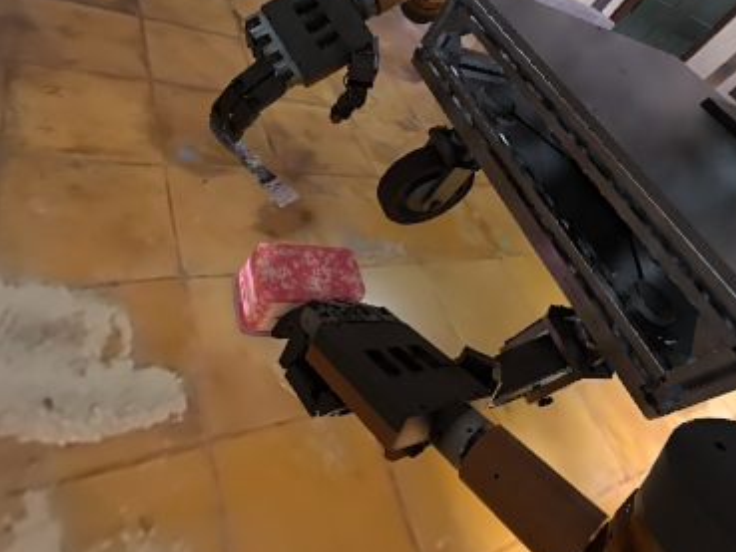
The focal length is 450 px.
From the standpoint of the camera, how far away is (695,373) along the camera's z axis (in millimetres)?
403

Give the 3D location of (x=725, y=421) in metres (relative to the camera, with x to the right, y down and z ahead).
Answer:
(0.172, 0.069, 0.241)

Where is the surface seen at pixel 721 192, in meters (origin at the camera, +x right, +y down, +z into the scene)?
(0.361, -0.089, 0.482)

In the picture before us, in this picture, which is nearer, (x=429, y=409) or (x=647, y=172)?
(x=429, y=409)

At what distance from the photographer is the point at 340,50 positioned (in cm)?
60.4

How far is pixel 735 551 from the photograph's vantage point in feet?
0.638

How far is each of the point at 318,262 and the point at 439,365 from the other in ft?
0.719

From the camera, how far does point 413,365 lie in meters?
0.425

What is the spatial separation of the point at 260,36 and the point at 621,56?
533 millimetres

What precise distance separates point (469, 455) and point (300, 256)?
1.047ft

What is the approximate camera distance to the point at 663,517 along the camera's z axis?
0.736ft

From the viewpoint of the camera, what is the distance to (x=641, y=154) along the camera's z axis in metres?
0.440

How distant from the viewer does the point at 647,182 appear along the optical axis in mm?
413

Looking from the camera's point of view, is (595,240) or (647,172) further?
(595,240)

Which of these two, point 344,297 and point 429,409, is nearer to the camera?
point 429,409

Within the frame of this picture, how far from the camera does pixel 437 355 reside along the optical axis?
0.453 m

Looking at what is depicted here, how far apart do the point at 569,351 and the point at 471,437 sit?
26.3 cm
